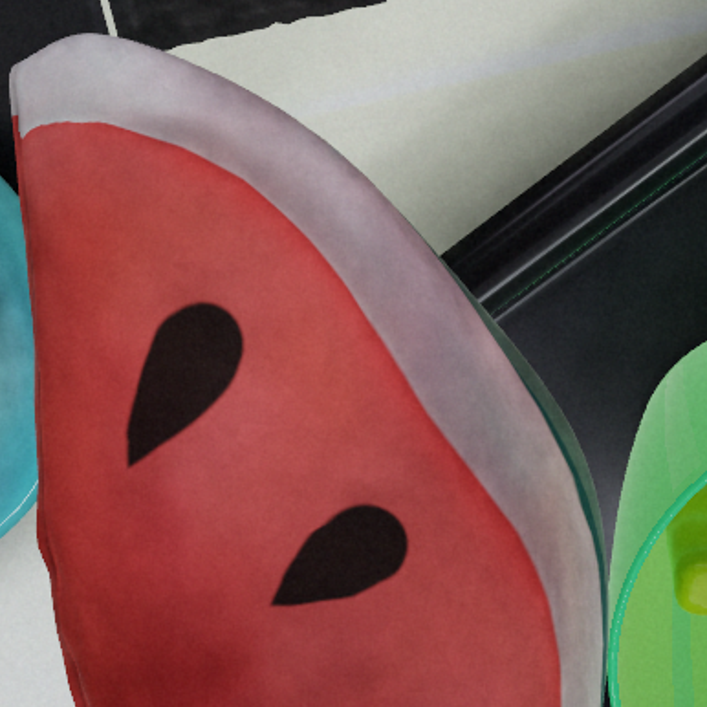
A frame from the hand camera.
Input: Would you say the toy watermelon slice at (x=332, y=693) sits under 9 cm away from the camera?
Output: nope
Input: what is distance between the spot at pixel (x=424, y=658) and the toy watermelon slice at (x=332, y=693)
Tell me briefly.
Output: Roughly 0.9 cm in a straight line.
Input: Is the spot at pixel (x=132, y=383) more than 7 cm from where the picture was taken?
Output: yep
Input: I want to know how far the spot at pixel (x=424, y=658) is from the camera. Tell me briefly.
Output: It's 12.9 cm away.
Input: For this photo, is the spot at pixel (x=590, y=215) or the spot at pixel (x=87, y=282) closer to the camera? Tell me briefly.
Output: I'd say the spot at pixel (x=87, y=282).
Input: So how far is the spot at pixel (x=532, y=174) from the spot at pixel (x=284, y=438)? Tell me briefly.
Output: 14.8 cm or so.
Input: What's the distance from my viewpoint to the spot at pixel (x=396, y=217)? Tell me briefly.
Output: Its depth is about 13.0 cm.
